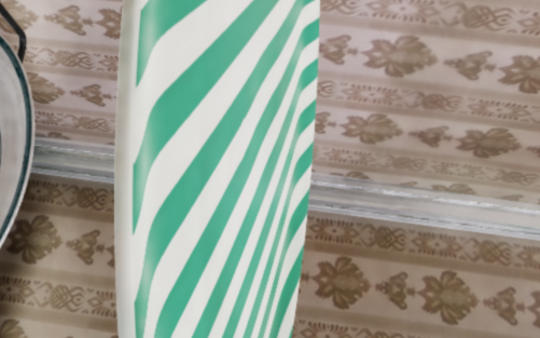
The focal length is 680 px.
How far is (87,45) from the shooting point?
28.09 inches

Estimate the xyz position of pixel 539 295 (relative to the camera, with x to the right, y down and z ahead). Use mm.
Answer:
(339, 158, 902)

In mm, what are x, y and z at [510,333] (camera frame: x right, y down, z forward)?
(294, 201, 879)

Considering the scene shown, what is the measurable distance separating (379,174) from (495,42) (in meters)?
0.29

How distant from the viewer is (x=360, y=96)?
0.75 m

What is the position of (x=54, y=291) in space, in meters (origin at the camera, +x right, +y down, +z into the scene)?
(-0.276, 0.156, 0.857)

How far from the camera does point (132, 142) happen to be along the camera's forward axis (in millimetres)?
90

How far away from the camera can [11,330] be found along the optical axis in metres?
0.83

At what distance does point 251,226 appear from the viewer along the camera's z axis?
20.5cm

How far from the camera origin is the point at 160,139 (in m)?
0.12

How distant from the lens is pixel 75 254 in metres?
0.88

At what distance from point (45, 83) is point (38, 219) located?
20.7 centimetres

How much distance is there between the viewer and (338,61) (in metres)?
0.70

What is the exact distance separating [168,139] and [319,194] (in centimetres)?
78.3

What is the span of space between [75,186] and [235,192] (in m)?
0.79

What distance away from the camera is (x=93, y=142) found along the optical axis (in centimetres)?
91.0
